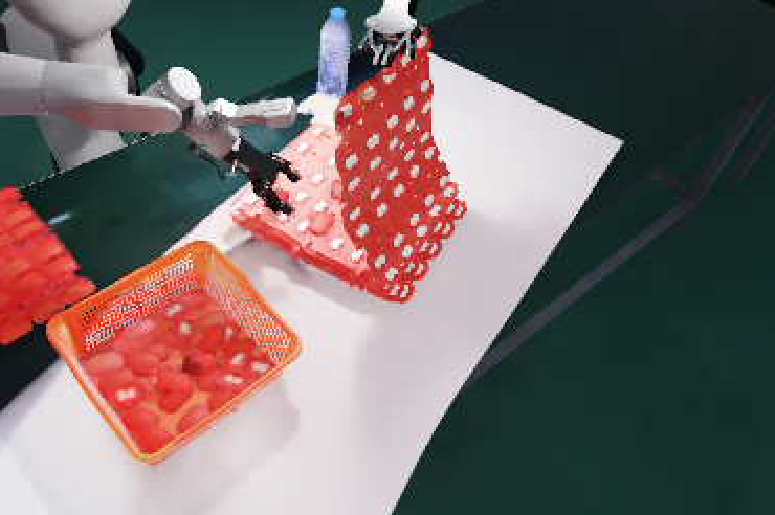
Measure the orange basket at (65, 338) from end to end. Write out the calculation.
Physical size ≈ 28.7 cm
Edges: (92, 401), (251, 284)
Apparent size = sqrt((251 - 92)^2 + (401 - 284)^2) = 197 px
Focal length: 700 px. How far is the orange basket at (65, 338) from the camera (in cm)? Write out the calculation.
Distance from the camera = focal length * physical size / apparent size = 700 * 28.7 / 197 = 102.0 cm
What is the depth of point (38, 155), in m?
2.502
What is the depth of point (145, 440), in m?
1.006
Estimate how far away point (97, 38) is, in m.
1.396
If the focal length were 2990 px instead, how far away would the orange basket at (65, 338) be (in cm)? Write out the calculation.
Distance from the camera = focal length * physical size / apparent size = 2990 * 28.7 / 197 = 435.6 cm
